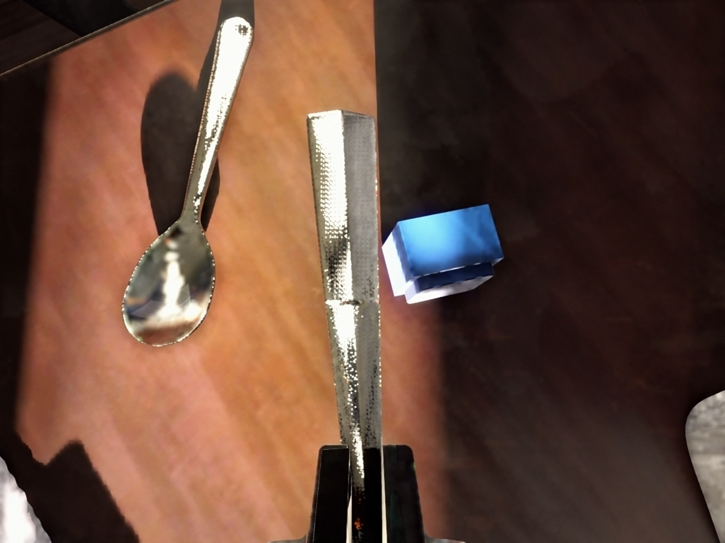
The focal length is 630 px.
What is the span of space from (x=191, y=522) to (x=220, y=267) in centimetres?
8.7

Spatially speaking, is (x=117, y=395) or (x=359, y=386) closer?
(x=359, y=386)

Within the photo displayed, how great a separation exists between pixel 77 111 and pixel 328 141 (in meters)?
0.12

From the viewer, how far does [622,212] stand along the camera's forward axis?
0.25 m

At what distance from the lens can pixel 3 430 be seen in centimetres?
20.4

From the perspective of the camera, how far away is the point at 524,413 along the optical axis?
22.9cm

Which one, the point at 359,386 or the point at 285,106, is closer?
the point at 359,386

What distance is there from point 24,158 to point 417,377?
16.2cm

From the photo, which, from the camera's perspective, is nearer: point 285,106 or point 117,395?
point 117,395

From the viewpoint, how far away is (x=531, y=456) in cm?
22.6

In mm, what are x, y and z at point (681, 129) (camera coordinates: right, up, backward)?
(136, 60, -267)

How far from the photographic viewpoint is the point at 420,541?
0.368ft

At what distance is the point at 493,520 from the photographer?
219mm

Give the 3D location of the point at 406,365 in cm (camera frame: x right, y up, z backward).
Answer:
(1.6, -3.4, -22.7)

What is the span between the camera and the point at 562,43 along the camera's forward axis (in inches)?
10.58

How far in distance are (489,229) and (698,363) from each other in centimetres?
10.7

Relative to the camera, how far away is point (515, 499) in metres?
0.22
